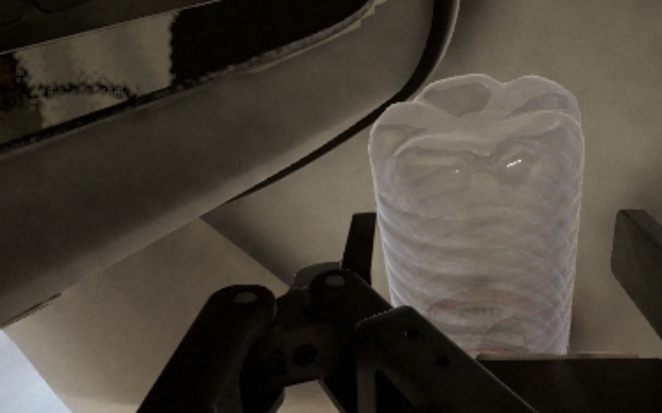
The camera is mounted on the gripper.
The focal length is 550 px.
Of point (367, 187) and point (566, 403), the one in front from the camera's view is point (566, 403).
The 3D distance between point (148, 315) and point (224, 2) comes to 22.2 centimetres.
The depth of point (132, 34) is 9.3 centimetres.
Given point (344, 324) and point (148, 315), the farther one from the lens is point (148, 315).
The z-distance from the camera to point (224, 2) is 10.3 centimetres.
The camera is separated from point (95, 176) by 9.2 centimetres.
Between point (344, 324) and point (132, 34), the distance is 6.3 centimetres.
